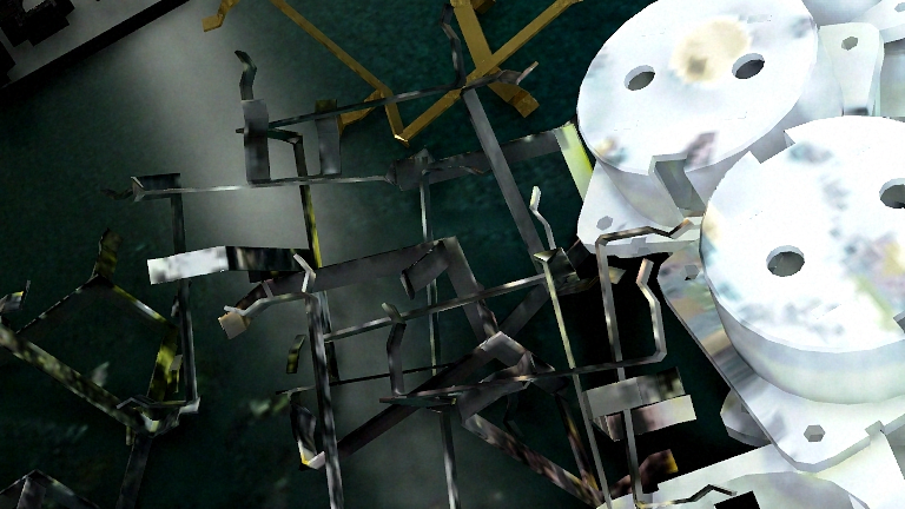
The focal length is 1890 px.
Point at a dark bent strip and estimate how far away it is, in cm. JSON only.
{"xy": [10, 349], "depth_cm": 33.5}
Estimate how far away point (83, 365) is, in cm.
37.4
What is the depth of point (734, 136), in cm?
29.2
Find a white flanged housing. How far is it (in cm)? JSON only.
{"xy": [828, 337], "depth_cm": 26.1}
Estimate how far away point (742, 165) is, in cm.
28.1
